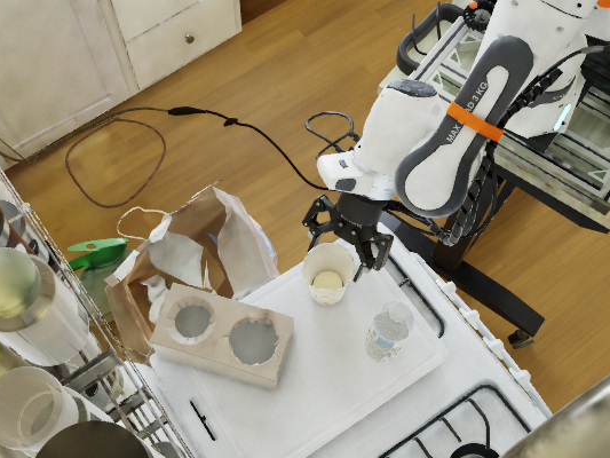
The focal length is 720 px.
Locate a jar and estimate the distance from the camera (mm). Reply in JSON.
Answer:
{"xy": [6, 291], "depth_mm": 439}

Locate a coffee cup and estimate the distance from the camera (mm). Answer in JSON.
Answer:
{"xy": [330, 251], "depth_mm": 1235}

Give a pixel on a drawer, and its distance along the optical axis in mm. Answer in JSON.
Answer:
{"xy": [176, 31], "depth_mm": 2488}

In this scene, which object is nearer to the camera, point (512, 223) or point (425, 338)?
point (425, 338)

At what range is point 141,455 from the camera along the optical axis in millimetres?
365

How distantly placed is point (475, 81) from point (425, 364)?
53.7 centimetres

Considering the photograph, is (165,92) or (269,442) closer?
(269,442)

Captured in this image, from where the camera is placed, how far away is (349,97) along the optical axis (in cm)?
263.6

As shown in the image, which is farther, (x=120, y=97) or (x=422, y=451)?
(x=120, y=97)

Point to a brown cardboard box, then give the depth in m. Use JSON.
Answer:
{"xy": [263, 353], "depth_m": 1.245}

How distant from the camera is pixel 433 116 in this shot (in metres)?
1.02

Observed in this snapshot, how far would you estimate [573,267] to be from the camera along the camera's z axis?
2.37 meters

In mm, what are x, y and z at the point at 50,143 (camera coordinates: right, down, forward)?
(-902, -303, 2530)

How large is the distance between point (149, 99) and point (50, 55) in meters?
0.47

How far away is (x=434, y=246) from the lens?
2.21 meters

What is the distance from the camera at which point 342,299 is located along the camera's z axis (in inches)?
50.66

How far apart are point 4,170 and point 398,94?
1.88 m

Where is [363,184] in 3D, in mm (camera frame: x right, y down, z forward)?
(87, -66, 1076)

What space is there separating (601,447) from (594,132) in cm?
144.4

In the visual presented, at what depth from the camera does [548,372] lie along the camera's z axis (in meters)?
2.22

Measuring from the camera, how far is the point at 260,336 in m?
1.26
